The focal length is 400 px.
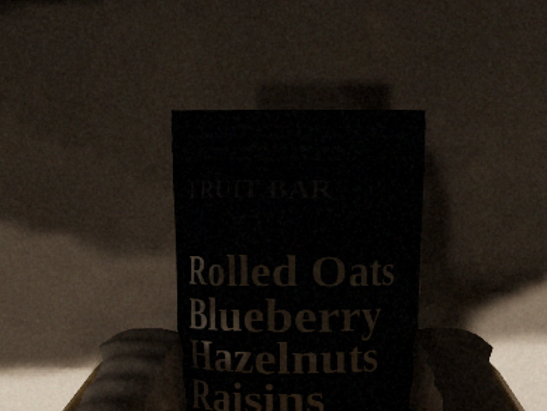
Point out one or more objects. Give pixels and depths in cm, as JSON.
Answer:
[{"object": "blueberry fruit bar", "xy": [252, 217], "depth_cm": 9.2}]

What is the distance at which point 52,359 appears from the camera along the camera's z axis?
0.752ft

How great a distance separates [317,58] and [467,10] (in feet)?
0.25

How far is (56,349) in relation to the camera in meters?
0.23

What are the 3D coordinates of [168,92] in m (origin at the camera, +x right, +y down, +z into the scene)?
(-0.052, -0.057, 0.217)

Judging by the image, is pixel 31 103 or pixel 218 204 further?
pixel 31 103

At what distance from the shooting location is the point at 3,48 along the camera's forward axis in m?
0.23

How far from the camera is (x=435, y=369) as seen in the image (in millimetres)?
73

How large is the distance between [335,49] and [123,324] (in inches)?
7.20

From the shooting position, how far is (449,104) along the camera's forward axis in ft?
0.64

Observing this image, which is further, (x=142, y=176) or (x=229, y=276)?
(x=142, y=176)

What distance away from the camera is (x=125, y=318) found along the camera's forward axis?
222mm

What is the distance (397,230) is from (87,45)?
201 mm

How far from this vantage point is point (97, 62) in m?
0.22

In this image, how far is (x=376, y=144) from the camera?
0.317 ft

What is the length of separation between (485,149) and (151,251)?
180 mm

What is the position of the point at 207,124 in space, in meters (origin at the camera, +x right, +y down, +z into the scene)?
(-0.015, -0.019, 0.101)
